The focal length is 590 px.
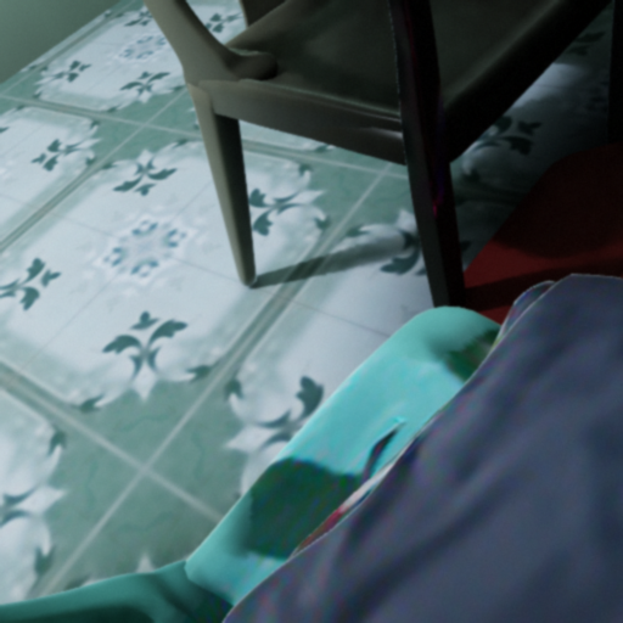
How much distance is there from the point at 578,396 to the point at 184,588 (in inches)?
9.58

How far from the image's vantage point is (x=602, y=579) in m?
0.219

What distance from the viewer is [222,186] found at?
0.925m

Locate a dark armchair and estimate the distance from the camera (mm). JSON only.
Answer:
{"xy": [458, 68], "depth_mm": 659}

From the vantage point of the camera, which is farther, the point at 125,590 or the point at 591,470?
the point at 125,590

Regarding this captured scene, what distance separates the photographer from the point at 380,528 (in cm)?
26.5

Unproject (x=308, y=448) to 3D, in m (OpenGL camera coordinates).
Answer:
(-0.002, -0.091, -0.392)

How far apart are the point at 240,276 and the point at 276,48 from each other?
0.428 meters

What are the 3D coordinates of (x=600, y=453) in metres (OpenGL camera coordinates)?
(0.120, -0.059, -0.245)

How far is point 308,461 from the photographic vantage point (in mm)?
388

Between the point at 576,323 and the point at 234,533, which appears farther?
the point at 234,533

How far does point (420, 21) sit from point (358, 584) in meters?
0.401

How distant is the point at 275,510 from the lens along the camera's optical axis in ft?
1.225

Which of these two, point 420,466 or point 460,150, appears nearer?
point 420,466

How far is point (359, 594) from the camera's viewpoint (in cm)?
24.6

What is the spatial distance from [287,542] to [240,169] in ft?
2.157

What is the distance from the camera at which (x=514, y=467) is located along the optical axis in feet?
0.848

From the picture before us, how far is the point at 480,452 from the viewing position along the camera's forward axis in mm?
270
